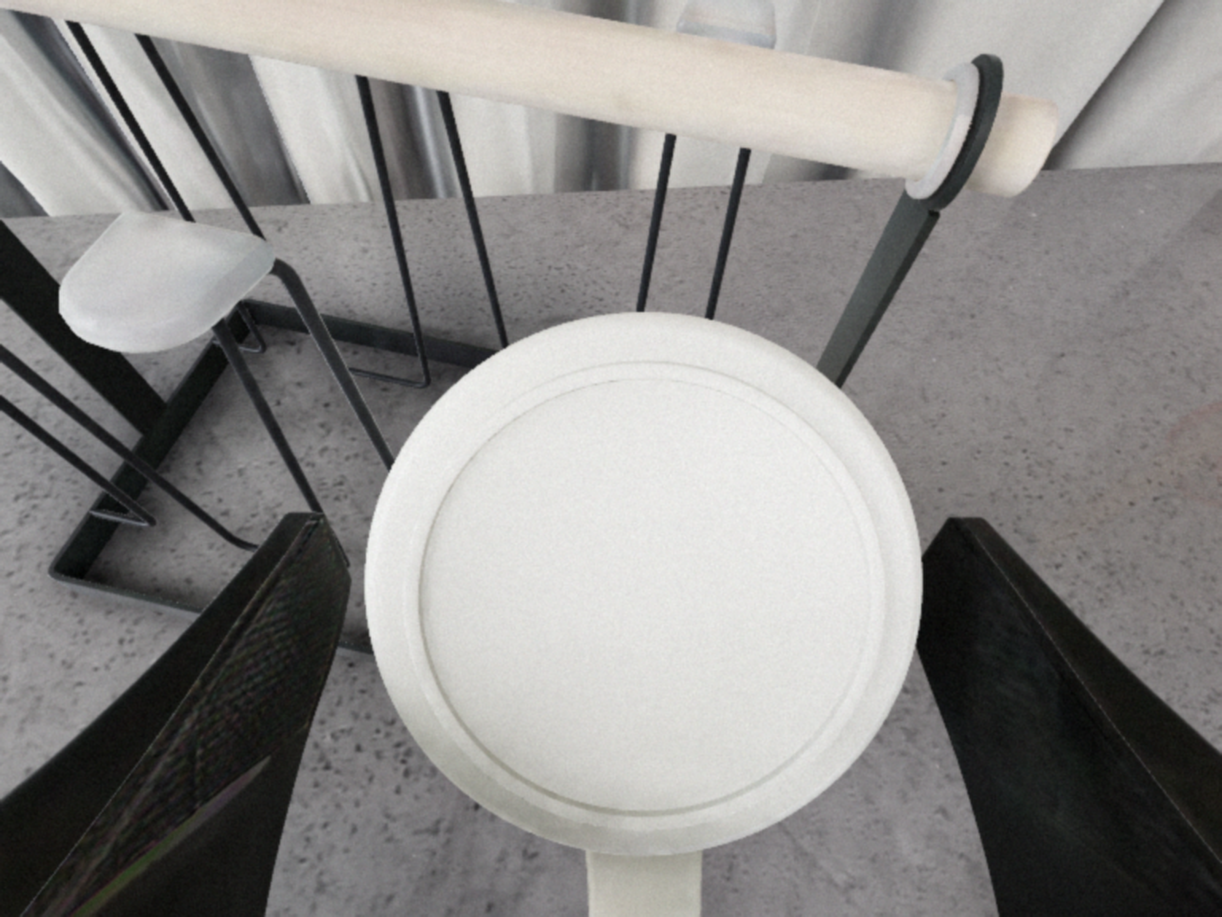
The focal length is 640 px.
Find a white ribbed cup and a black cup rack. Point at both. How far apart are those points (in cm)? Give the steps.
White ribbed cup: pixel (622, 663), depth: about 8.5 cm
Black cup rack: pixel (941, 123), depth: about 9.2 cm
Offset across the image: about 8.7 cm
Depth offset = 9.2 - 8.5 = 0.7 cm
Straight-line distance = sqrt(offset across the image^2 + depth offset^2) = sqrt(8.7^2 + 0.7^2) = 8.7 cm
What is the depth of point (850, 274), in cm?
33.0
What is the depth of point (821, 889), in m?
0.192
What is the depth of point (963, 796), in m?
0.207
